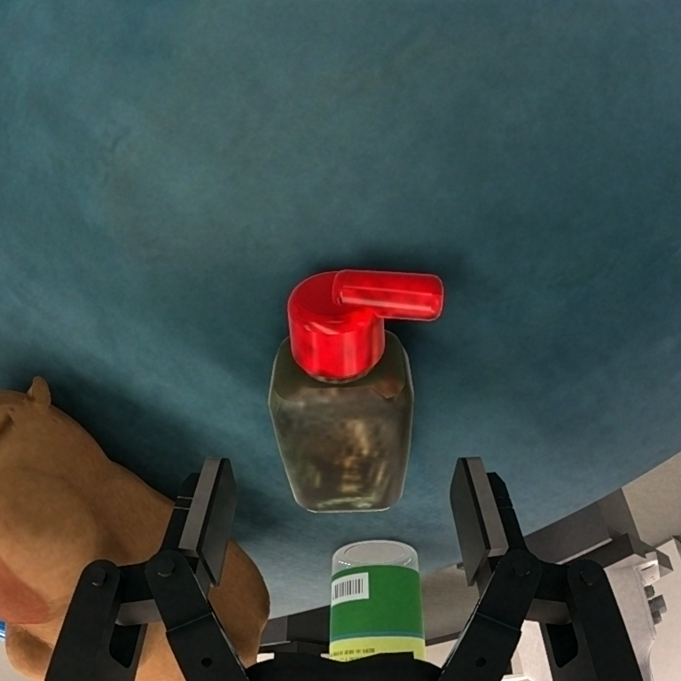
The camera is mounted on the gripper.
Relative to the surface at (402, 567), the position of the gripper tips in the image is higher.
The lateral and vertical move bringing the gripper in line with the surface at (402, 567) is 3.7 centimeters to the right and 14.4 centimeters down.
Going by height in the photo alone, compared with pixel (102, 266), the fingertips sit lower.
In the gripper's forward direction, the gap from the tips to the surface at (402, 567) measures 4.2 centimeters.
